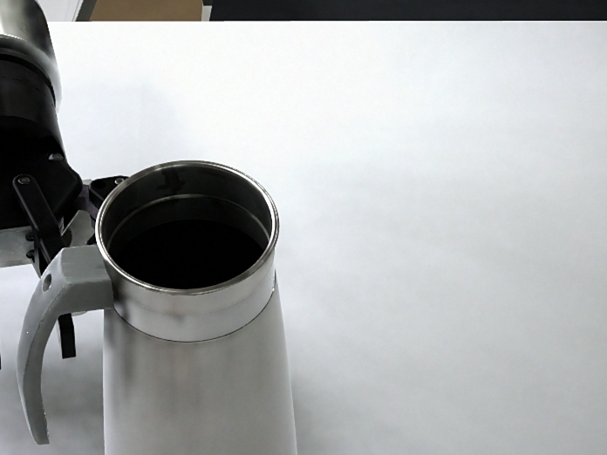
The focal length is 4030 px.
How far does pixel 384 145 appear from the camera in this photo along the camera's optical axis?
2.20 m

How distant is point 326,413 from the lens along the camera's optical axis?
207.2 centimetres

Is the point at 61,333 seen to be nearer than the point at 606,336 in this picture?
Yes

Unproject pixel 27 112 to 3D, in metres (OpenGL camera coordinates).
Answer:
(-0.137, 0.057, -2.004)

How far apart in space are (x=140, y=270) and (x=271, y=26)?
0.38 metres

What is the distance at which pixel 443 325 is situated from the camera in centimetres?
211.1

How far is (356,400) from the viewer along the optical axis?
6.815ft

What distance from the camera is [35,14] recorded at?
206.5 centimetres

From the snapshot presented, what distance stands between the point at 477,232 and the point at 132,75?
225mm

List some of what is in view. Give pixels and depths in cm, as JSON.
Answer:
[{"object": "steel jug", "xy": [169, 255], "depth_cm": 192.1}]

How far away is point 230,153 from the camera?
7.218 ft

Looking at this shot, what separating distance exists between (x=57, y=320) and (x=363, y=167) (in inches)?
12.41

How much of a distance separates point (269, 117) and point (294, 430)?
1.029 ft

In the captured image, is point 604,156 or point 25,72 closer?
point 25,72

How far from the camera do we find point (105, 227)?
1856 mm

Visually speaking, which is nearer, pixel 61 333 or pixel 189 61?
pixel 61 333

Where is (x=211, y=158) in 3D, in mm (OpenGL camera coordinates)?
(-50, 38, -2198)

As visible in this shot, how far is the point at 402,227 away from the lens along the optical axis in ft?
7.09
